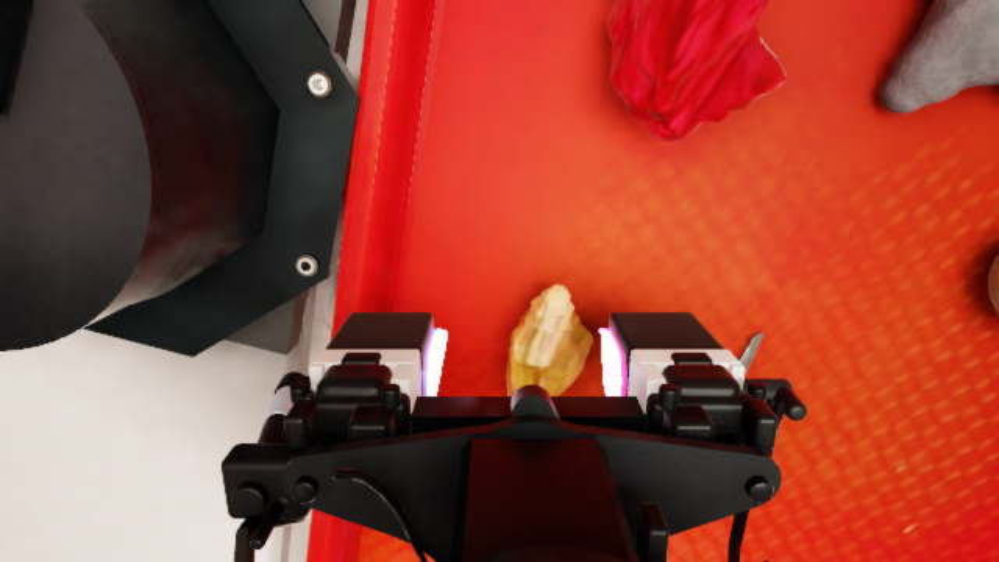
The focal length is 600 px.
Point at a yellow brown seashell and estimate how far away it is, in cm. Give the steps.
Position in the image: (565, 344)
Endpoints: (510, 340), (592, 340)
Apparent span = 592 − 510 = 82 px
Actual span ≈ 3.0 cm
Depth = focal length × actual span ÷ apparent span = 600 × 3.0 ÷ 82 = 22.0 cm
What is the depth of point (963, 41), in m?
0.175
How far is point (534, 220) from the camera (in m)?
0.222
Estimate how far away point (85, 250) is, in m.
0.145
